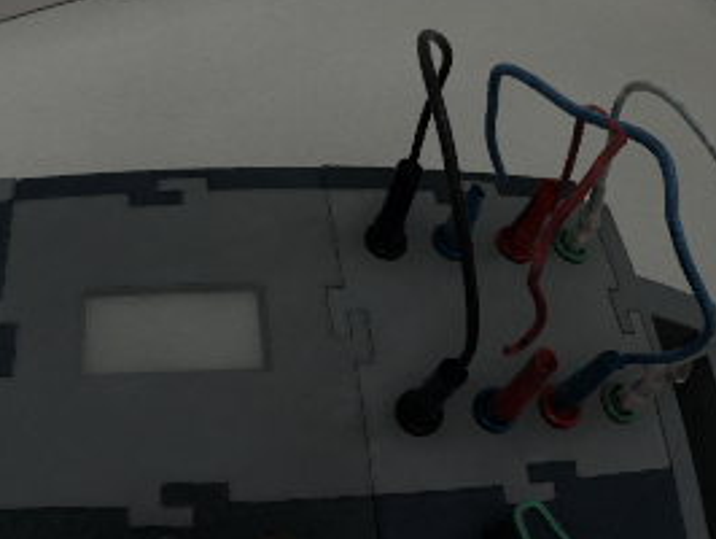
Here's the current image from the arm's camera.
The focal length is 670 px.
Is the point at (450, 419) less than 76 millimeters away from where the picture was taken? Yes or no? no
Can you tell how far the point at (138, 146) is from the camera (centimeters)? roughly 32.6 centimeters
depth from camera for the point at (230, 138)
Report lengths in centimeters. roughly 34.1 centimeters
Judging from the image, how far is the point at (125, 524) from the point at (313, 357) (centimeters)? roughly 6.7 centimeters
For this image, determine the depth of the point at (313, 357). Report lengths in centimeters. roughly 18.3 centimeters
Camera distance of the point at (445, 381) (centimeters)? roughly 16.0 centimeters
